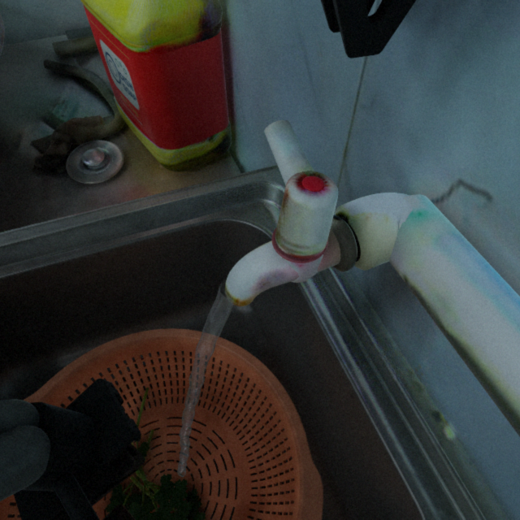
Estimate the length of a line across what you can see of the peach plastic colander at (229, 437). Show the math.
Actual size ≈ 27.3 cm
Edges: (94, 348), (323, 499)
Apparent size = sqrt((323 - 94)^2 + (499 - 348)^2) = 274 px
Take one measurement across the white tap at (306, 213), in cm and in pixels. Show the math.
Actual size ≈ 5.7 cm
Edges: (298, 140), (311, 257)
Apparent size = sqrt((311 - 298)^2 + (257 - 140)^2) = 118 px
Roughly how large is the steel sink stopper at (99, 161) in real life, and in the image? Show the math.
Actual size ≈ 8.8 cm
Edges: (66, 161), (124, 161)
Apparent size = 124 - 66 = 58 px
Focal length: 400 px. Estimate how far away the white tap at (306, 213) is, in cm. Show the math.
Depth = focal length * actual size / apparent size = 400 * 5.7 / 118 = 19.3 cm
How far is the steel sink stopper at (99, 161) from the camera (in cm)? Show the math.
Depth = focal length * actual size / apparent size = 400 * 8.8 / 58 = 60.7 cm
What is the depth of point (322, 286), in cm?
39.7
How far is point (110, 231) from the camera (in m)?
0.423
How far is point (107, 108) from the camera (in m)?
0.717
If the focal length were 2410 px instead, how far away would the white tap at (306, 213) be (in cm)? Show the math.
Depth = focal length * actual size / apparent size = 2410 * 5.7 / 118 = 116.4 cm
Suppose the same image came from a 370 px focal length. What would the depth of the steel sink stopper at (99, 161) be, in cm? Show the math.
Depth = focal length * actual size / apparent size = 370 * 8.8 / 58 = 56.1 cm
